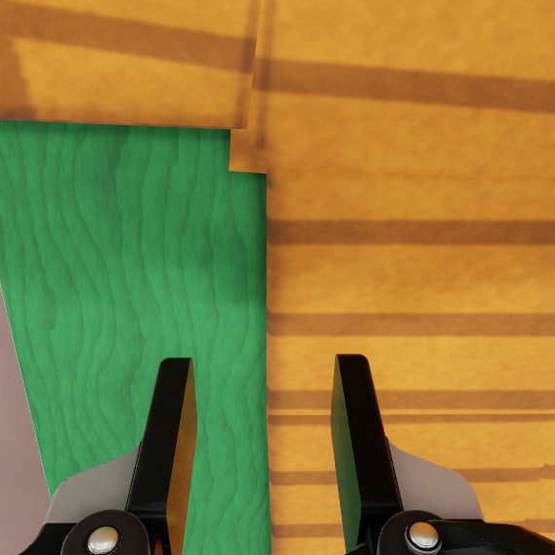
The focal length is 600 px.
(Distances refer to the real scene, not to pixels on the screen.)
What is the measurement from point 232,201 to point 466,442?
0.099m

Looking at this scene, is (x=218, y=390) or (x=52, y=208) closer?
(x=52, y=208)

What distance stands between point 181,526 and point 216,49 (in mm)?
88

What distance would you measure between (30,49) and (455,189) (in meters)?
0.091

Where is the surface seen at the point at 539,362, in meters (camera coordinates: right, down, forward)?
(0.068, 0.022, 0.157)

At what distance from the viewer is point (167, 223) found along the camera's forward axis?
0.454ft

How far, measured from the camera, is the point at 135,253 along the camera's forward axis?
143 millimetres

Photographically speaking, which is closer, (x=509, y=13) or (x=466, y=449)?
(x=509, y=13)

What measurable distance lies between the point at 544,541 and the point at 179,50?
9.9 centimetres

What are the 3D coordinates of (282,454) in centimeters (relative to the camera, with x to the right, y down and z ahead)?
(0.2, 5.2, 17.5)

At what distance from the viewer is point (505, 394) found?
0.163 metres

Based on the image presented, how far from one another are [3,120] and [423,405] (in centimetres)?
12.6

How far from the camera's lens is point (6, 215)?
0.137 metres

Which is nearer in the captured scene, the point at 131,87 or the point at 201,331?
the point at 131,87

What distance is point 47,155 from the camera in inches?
5.08

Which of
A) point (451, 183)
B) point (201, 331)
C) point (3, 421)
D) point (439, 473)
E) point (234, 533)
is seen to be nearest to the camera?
point (439, 473)

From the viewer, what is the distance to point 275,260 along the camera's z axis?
139 mm

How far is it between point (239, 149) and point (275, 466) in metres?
0.099

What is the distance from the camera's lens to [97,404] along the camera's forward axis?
0.170 m

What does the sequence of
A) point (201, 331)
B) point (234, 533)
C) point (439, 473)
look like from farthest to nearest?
point (234, 533) → point (201, 331) → point (439, 473)

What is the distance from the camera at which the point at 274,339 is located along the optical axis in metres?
0.152

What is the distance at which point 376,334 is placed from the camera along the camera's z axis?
0.151 m

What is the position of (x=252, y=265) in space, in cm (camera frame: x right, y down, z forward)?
(-0.6, -0.3, 14.5)
